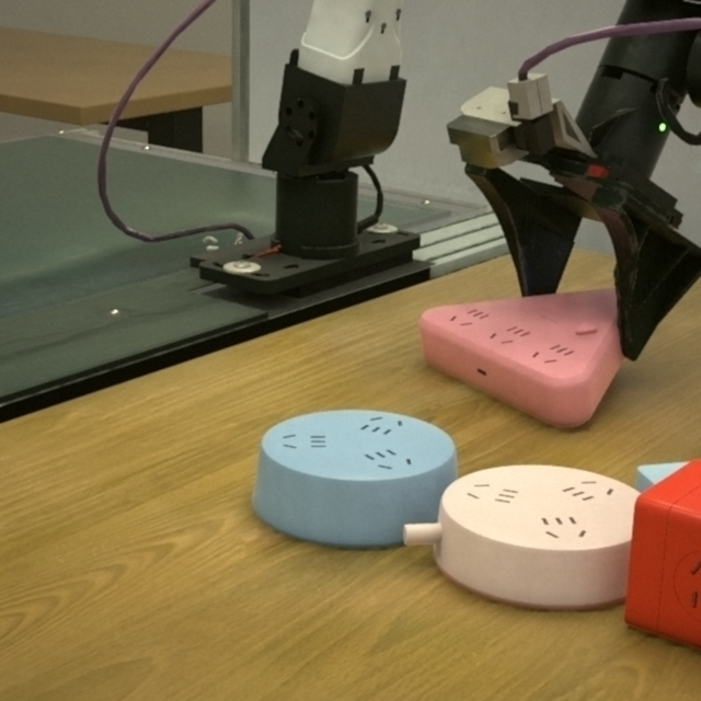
Tell me if the spot at 447,101 is beyond 140in from the camera.
no
For this photo, is the pink round socket at 494,546 or the pink triangular power strip at 536,340 closer to the camera? Answer in a sentence.
Out of the pink round socket at 494,546 and the pink triangular power strip at 536,340, closest to the camera is the pink round socket.
Find the depth of the blue round socket at 367,460. In inches, please. Roughly is fine. Answer in a sentence.
Looking through the camera, the blue round socket at 367,460 is about 30in away.
Could you estimate how far the spot at 548,351 is from the camera, in inches? Roughly is fine. Answer in a sentence.
From the look of it, the spot at 548,351 is 36in from the camera.
Are the camera and the spot at 138,126 more than 200in apart?
no
distance the blue round socket at 367,460 and the pink round socket at 494,546
In inches, please. Roughly is fine. Answer in a sentence.
Taking depth into account, the blue round socket at 367,460 and the pink round socket at 494,546 are 4in apart.
So how far away from us is the spot at 177,329 in this picture, in inches? Roughly is fine. Answer in a sentence.
Looking through the camera, the spot at 177,329 is about 41in away.
Say how far the pink triangular power strip at 536,340 is from the spot at 668,583. In inches, please. Roughly is fine. Answer in a sentence.
The pink triangular power strip at 536,340 and the spot at 668,583 are 12in apart.
